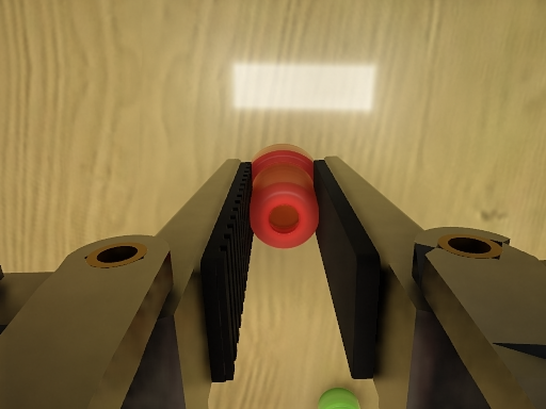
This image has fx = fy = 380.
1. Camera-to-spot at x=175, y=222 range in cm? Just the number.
6.2
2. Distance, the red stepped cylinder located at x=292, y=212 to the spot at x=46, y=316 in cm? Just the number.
8.0
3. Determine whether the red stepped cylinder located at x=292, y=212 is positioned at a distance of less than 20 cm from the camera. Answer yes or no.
Yes.
